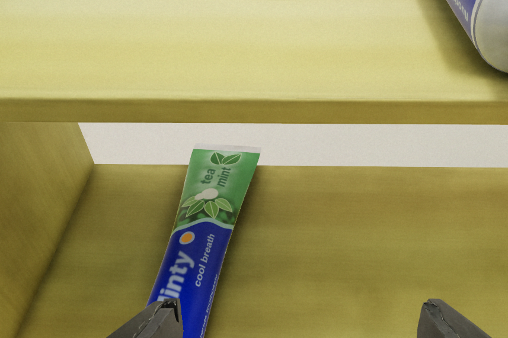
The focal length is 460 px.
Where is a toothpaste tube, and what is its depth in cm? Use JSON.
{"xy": [230, 167], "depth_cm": 30.9}
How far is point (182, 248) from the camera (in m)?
0.248
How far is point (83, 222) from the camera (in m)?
0.297
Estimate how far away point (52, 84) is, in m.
0.112
